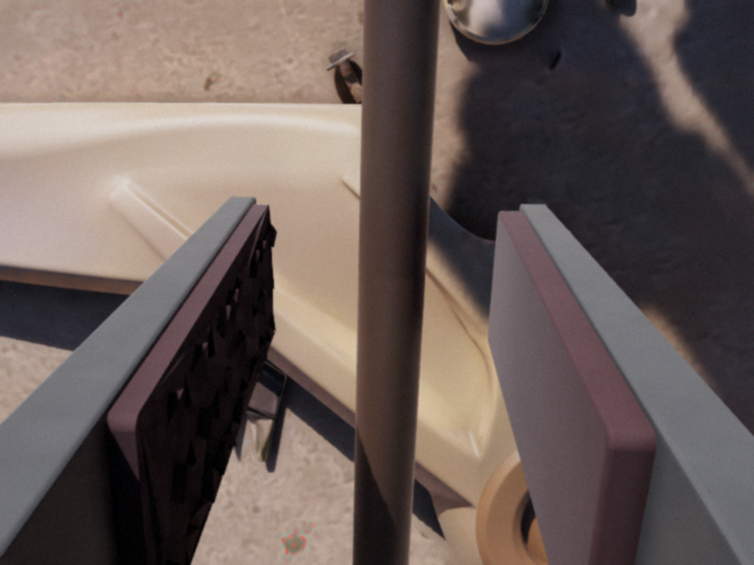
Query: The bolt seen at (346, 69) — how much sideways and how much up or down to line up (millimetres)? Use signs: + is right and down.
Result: (-21, -7)
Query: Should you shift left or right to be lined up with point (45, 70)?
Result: left
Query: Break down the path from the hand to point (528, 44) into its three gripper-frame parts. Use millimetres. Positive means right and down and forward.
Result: (61, -17, 251)
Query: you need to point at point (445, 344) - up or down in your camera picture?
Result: down
